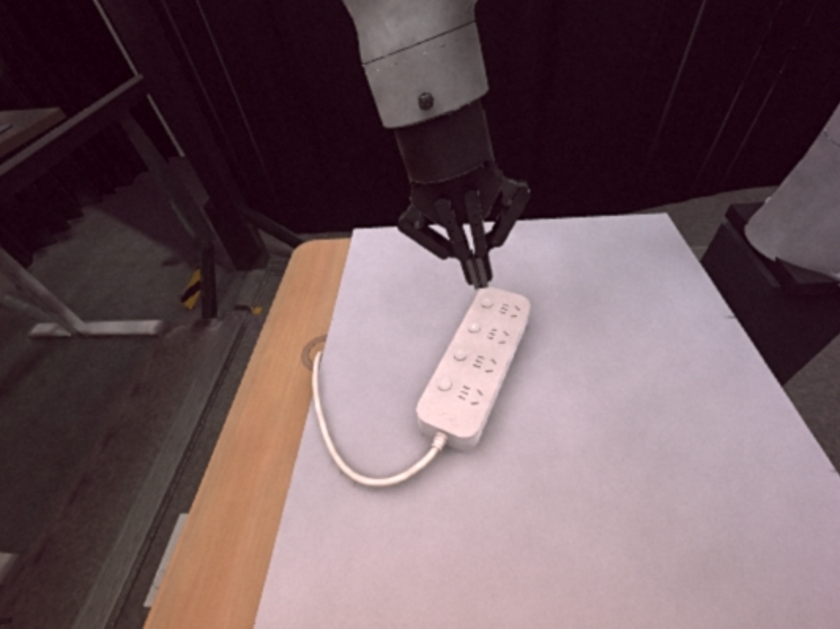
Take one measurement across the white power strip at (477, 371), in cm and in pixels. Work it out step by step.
Physical size ≈ 6.9 cm
Edges: (442, 357), (502, 382)
Apparent size = √((502 - 442)² + (382 - 357)²) = 65 px
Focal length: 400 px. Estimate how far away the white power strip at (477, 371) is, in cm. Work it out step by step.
Depth = focal length · physical size / apparent size = 400 · 6.9 / 65 = 42.5 cm
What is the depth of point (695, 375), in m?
0.437
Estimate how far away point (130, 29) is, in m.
1.058
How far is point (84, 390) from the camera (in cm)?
140.4
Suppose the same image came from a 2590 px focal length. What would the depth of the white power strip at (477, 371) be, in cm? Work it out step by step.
Depth = focal length · physical size / apparent size = 2590 · 6.9 / 65 = 274.9 cm
